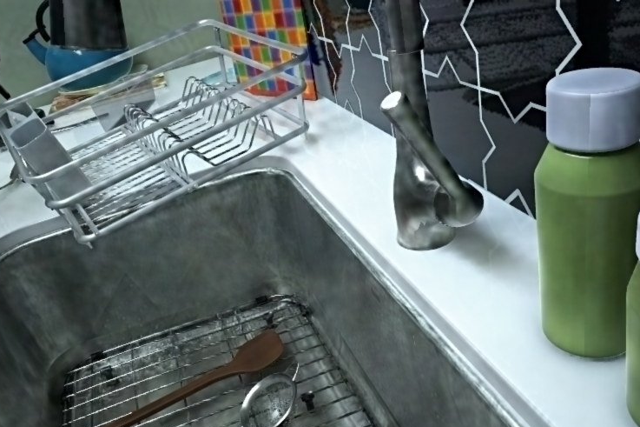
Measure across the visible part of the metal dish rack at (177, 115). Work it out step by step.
Real span ~ 36.5 cm
Opposite edges: (29, 183), (308, 53)
Apparent span = sqrt((308 - 29)**2 + (183 - 53)**2) = 308 px
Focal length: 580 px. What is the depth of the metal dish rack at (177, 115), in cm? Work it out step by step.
Distance from the camera = focal length * real span / apparent span = 580 * 36.5 / 308 = 68.7 cm
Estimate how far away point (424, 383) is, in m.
0.497
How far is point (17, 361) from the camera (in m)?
0.730
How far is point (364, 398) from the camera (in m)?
0.695
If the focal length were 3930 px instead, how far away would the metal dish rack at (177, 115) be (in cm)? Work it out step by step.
Distance from the camera = focal length * real span / apparent span = 3930 * 36.5 / 308 = 465.7 cm
